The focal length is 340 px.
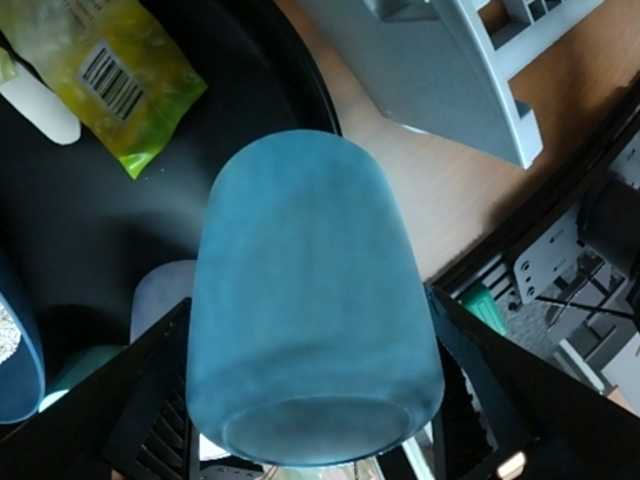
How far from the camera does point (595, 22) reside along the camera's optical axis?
163mm

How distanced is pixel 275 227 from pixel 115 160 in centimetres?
11.4

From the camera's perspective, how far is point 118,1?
87 mm

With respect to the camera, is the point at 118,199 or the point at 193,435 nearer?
the point at 193,435

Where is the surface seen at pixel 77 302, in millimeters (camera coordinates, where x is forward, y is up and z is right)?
(169, -39, -149)

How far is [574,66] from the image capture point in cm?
18.0

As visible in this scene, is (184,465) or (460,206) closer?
(184,465)

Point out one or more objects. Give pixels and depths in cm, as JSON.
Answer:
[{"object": "light blue cup", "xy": [314, 338], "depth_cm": 5.2}, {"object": "blue bowl", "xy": [7, 386], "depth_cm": 15.5}]

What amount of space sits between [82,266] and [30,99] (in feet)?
0.32

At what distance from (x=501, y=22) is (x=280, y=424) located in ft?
0.73

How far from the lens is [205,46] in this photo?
0.12 meters

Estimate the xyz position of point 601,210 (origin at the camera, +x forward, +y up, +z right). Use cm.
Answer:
(18.8, 2.2, 20.6)

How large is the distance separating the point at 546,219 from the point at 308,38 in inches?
7.81

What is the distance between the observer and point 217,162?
0.15m

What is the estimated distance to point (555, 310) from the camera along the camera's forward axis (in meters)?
1.22

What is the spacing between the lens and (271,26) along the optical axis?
11.6 cm

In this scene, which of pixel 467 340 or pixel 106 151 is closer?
pixel 467 340

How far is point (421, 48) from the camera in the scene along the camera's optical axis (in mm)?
81
